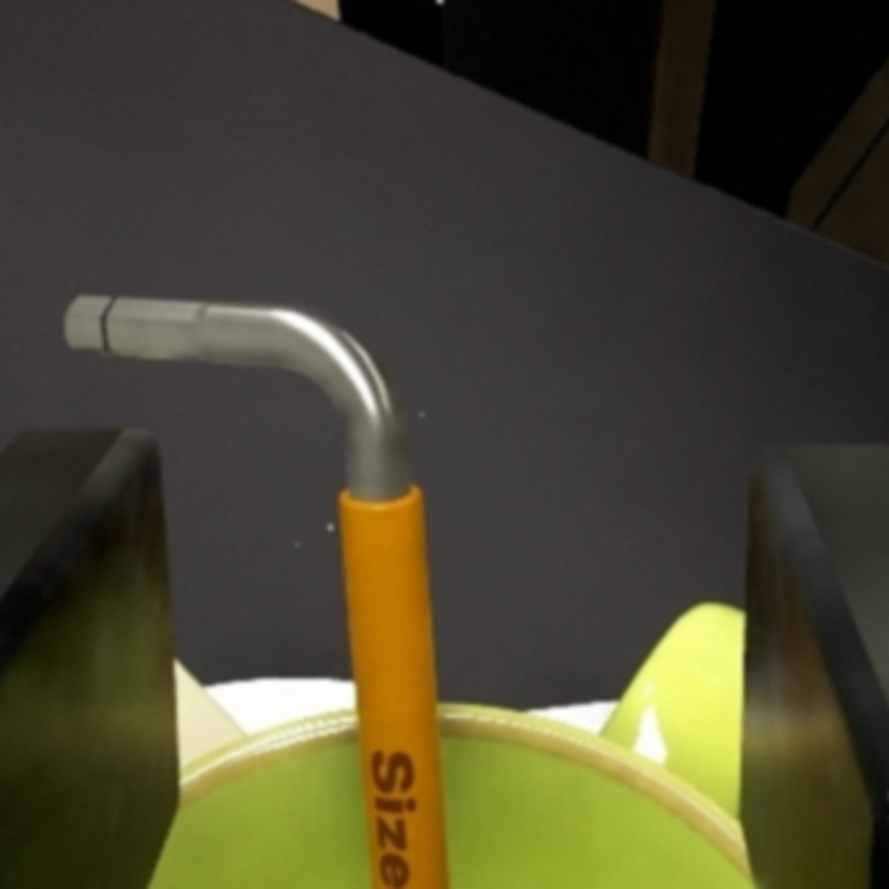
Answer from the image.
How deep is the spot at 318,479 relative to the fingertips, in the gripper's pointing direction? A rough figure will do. 27 cm
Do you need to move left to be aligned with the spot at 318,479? yes
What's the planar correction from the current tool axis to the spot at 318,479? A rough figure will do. left: 4 cm and down: 9 cm
